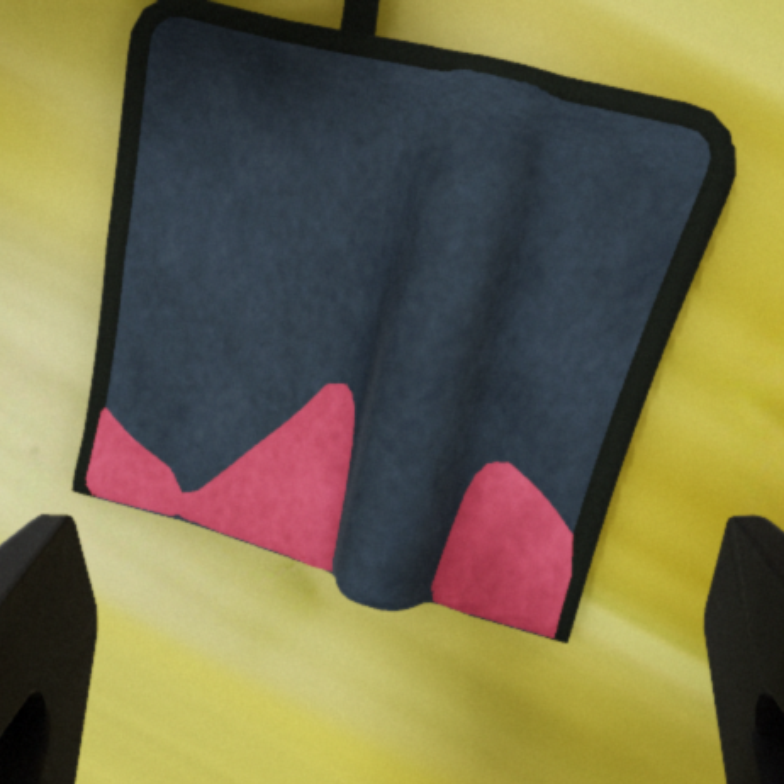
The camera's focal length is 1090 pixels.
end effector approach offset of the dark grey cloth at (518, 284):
157 mm
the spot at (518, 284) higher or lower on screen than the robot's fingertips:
higher
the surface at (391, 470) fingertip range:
159 mm
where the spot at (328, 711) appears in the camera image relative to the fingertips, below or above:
below
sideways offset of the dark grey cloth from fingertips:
right 28 mm
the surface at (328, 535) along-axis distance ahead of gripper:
130 mm
